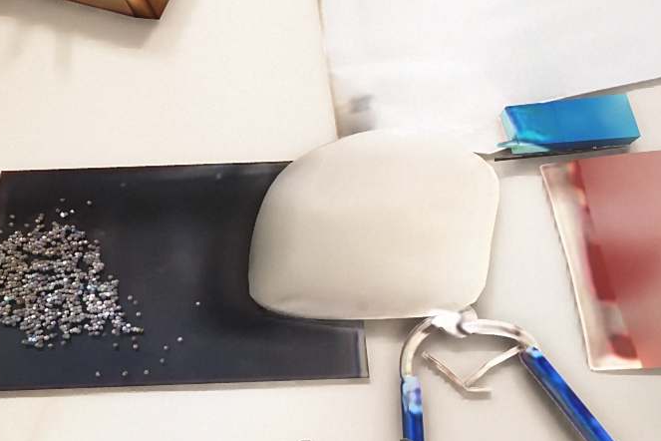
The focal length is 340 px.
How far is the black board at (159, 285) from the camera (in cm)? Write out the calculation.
Physical span ≈ 10.7 cm
Edge pixels: (155, 165), (163, 385)
Apparent span = √((163 − 155)² + (385 − 165)²) = 220 px
Depth = focal length × physical span ÷ apparent span = 340 × 10.7 ÷ 220 = 16.5 cm
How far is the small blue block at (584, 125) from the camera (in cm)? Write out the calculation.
Physical span ≈ 6.6 cm
Edge pixels: (505, 133), (635, 120)
Apparent span = √((635 − 505)² + (133 − 120)²) = 131 px
Depth = focal length × physical span ÷ apparent span = 340 × 6.6 ÷ 131 = 17.1 cm
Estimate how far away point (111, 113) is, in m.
0.185
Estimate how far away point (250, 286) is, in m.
0.152
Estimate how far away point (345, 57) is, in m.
0.192
